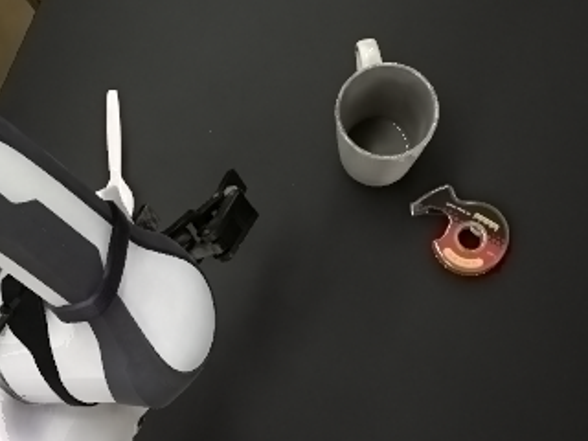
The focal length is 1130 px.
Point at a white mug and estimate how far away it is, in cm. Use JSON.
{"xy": [370, 105], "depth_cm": 103.8}
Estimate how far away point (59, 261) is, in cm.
56.7
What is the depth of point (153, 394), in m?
0.635
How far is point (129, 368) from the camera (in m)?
0.618
